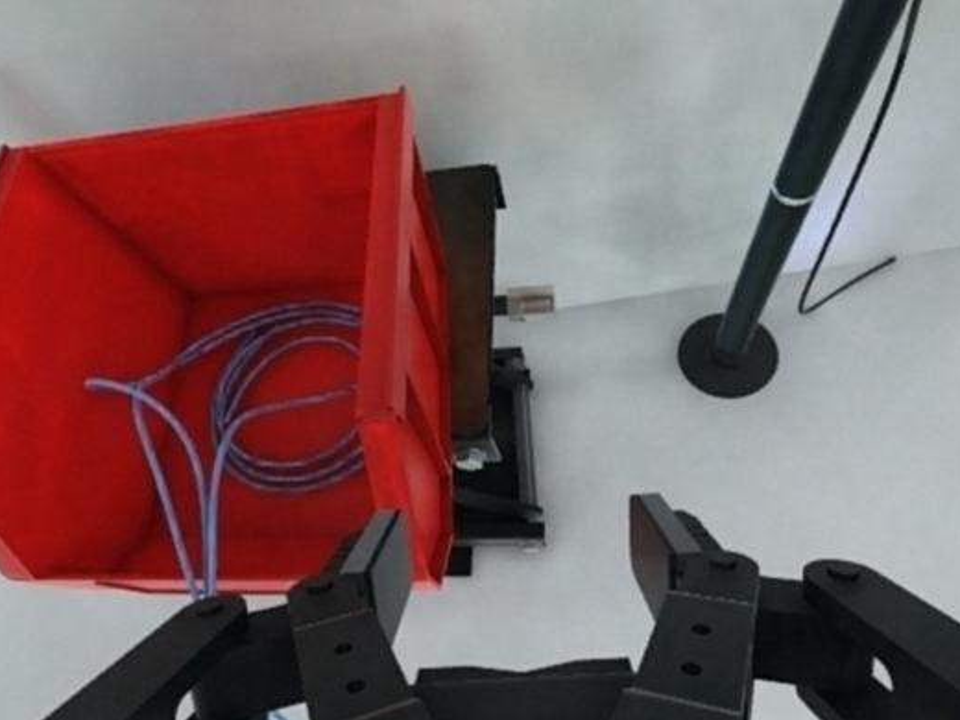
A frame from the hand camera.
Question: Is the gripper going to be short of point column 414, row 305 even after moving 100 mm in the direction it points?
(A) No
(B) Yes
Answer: B

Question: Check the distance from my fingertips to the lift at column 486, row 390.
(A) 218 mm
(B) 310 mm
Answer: A

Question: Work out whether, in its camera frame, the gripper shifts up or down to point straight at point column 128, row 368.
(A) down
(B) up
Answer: B

